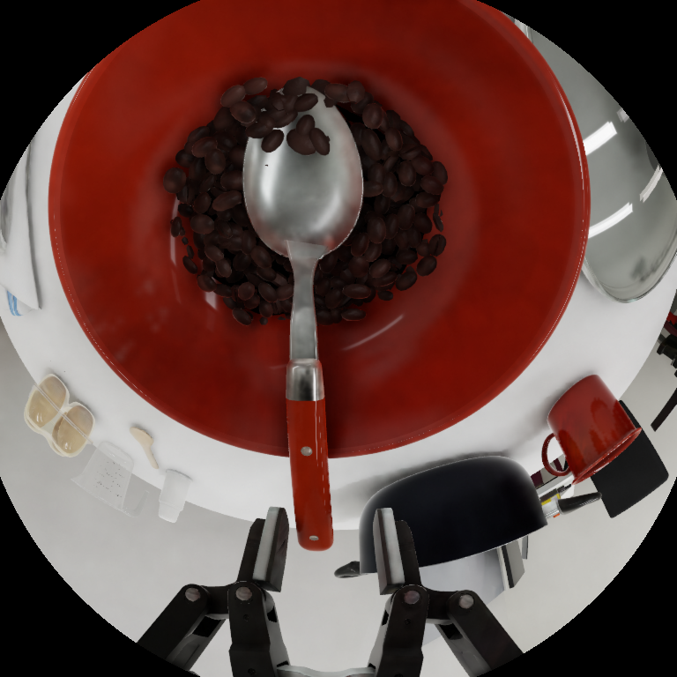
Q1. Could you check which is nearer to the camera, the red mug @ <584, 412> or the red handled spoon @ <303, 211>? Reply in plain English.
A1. It's the red handled spoon.

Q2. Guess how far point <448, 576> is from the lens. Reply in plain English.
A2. Around 32.4 inches.

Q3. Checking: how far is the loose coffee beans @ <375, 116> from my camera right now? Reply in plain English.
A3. 2.2 inches or so.

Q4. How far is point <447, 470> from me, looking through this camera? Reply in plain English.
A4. Roughly 8.5 inches from the viewpoint.

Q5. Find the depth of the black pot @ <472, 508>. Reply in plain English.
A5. 6.7 inches or so.

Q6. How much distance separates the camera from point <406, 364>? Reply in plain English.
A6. About 4.0 inches from the camera.

